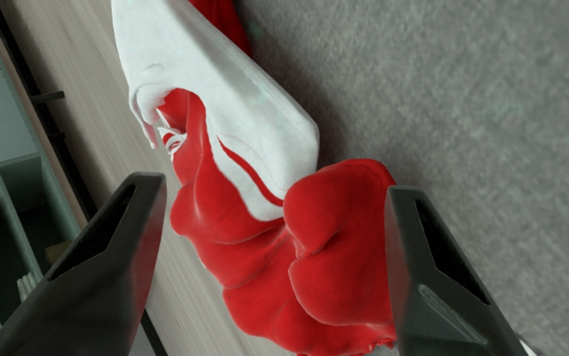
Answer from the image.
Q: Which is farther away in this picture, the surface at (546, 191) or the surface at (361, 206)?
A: The surface at (361, 206)
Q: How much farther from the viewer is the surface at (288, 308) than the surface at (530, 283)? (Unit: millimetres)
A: Approx. 80 millimeters
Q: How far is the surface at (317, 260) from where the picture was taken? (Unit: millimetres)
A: Approx. 175 millimeters
